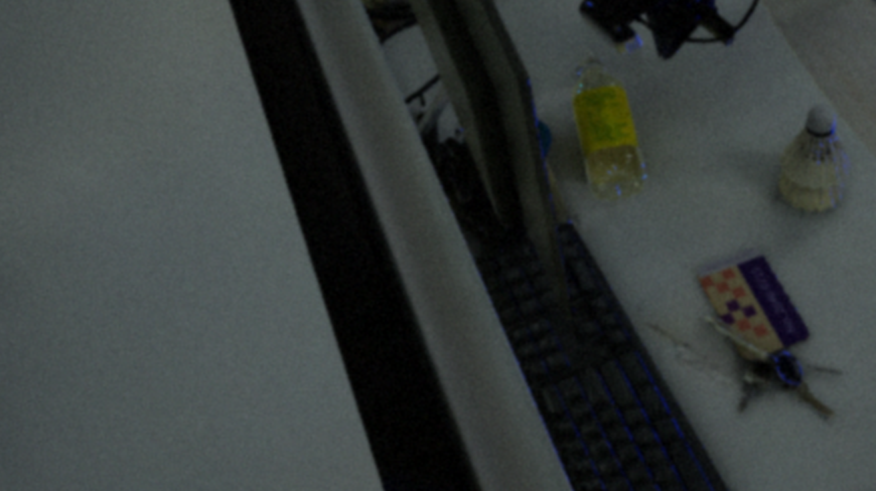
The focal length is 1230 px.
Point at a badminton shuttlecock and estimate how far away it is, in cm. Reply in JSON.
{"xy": [834, 170], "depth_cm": 114.7}
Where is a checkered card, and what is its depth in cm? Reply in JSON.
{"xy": [762, 300], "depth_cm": 112.2}
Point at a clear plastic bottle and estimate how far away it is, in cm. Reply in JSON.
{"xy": [623, 174], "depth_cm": 119.7}
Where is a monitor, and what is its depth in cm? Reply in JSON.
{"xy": [462, 1], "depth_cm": 98.6}
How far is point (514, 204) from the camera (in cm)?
107.8
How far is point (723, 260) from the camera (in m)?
1.155
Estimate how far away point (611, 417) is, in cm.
104.8
